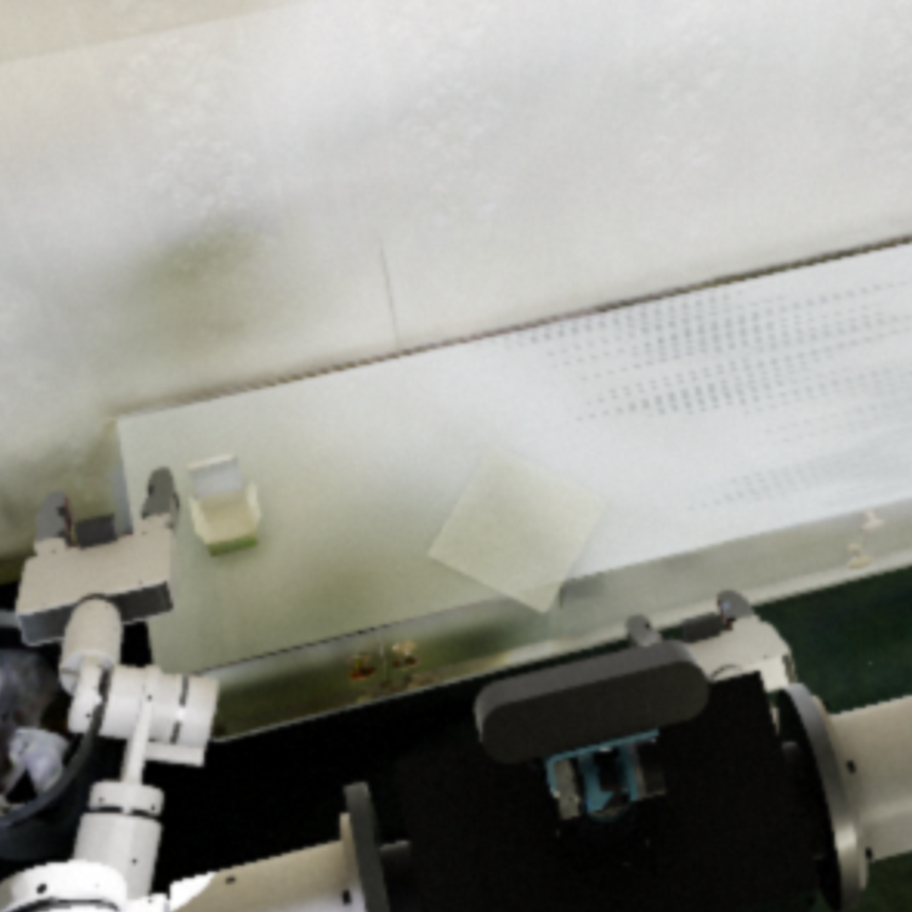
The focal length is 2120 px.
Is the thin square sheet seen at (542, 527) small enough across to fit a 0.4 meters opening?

yes

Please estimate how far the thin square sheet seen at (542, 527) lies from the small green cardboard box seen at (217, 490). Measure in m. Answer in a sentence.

It comes to 0.4 meters.

